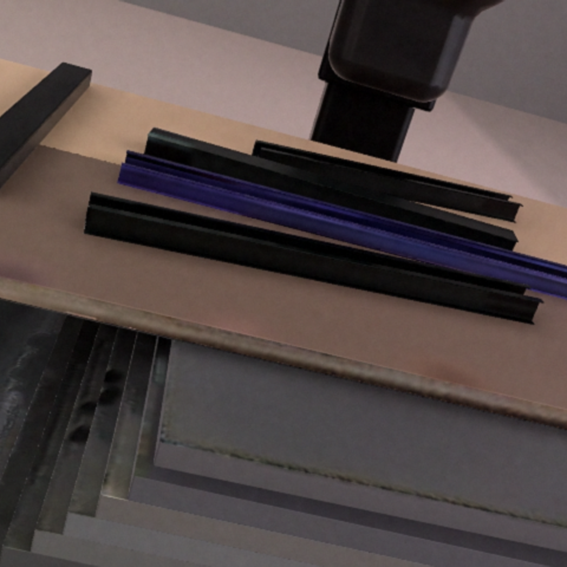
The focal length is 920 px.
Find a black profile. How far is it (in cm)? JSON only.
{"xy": [70, 82], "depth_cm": 106.0}
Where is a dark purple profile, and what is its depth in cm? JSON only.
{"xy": [141, 169], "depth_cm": 85.5}
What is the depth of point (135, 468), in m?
0.53
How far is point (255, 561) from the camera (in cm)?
55.3
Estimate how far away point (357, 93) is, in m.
1.49
